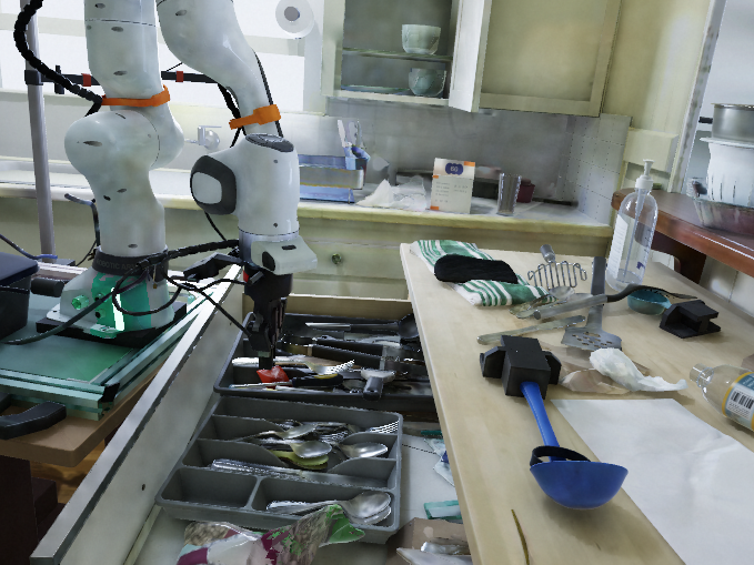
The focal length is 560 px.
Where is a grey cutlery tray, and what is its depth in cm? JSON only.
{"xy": [188, 475], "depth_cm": 75.0}
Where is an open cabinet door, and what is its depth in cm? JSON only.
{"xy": [471, 4], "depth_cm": 161.5}
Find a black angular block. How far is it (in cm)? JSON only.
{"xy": [694, 314], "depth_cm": 93.4}
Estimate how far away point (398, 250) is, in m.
1.793
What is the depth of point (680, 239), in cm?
110.0
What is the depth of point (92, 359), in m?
0.941
